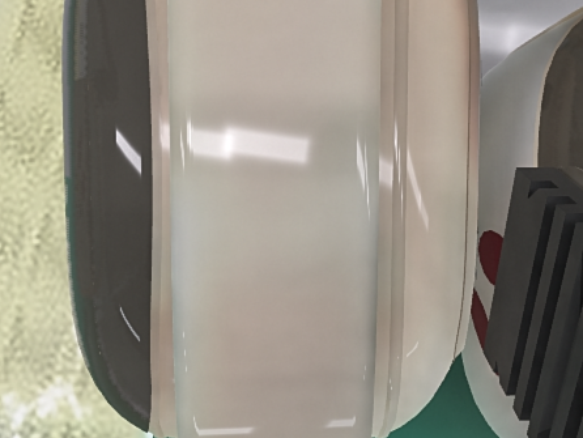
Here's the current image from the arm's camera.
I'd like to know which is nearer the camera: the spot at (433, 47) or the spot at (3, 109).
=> the spot at (433, 47)
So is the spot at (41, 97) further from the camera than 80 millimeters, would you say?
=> yes
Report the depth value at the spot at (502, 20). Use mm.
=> 185 millimeters
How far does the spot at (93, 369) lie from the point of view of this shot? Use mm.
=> 106 millimeters
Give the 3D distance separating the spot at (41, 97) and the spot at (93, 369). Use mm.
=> 98 millimeters
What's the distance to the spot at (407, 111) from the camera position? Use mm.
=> 100 millimeters
